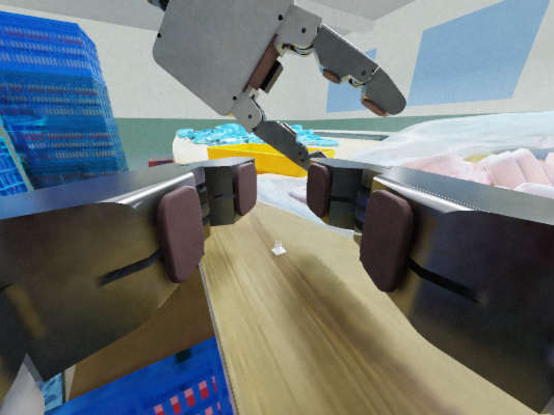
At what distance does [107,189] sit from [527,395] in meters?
0.101

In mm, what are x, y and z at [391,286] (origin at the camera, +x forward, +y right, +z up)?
(58, 32, -23)

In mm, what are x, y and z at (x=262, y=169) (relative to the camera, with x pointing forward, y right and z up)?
(368, -27, 70)

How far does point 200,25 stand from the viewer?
9.25 inches

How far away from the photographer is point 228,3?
8.78 inches

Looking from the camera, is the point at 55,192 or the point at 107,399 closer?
the point at 55,192

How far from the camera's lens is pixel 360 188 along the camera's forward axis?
101 mm

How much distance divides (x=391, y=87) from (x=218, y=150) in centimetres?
31.5

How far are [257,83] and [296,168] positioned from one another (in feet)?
0.430

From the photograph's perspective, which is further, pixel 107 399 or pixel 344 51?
pixel 107 399

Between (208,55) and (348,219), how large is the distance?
266mm

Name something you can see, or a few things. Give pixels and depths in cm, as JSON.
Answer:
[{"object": "pale pink housing", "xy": [529, 160], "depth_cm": 19.8}]

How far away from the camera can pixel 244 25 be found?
0.227 meters

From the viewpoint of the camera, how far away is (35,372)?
0.132 feet

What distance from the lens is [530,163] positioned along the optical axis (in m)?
0.197

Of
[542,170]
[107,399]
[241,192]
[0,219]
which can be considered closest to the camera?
[0,219]

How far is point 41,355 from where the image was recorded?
0.040 metres

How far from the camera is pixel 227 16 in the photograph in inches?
8.94
